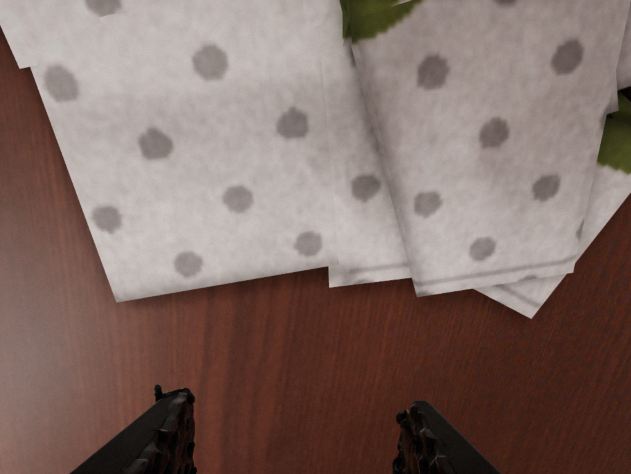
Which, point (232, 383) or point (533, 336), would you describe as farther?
point (533, 336)

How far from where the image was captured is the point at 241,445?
19.3 cm

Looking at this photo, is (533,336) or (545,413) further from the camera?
(545,413)

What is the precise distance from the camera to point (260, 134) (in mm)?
130

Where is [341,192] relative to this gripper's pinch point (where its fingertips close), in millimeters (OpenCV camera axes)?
(11, -48, 46)

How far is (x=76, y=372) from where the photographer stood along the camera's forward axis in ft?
0.537

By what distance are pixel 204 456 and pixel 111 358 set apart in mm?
58

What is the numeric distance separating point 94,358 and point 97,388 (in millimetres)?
13

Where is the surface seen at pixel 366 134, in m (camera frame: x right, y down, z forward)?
(0.014, -0.028, 0.133)

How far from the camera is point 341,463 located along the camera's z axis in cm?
21.0

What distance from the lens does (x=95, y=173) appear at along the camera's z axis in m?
0.129

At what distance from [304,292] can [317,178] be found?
46mm

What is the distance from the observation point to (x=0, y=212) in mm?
136

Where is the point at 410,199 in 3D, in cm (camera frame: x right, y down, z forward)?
(2.7, -1.0, 13.9)

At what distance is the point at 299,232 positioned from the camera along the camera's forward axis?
0.145 m

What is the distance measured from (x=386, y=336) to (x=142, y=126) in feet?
0.369

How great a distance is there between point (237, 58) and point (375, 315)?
0.331 ft

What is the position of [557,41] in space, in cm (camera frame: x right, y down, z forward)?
(6.1, -4.9, 12.4)

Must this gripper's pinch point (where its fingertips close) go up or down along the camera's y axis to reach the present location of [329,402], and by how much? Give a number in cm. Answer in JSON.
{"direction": "down", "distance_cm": 2.9}

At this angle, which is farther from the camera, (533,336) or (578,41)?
(533,336)

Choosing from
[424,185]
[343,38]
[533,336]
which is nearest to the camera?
[343,38]

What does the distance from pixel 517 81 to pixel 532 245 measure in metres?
0.052

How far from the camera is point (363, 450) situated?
0.209 m

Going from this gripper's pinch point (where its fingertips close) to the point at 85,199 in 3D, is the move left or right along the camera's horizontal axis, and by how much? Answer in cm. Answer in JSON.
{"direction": "left", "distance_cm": 5.9}

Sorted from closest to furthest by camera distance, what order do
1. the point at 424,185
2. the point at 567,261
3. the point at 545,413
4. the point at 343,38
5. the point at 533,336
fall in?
the point at 343,38 < the point at 424,185 < the point at 567,261 < the point at 533,336 < the point at 545,413

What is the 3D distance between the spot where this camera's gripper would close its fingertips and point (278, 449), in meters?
0.115

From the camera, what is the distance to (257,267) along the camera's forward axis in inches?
5.84
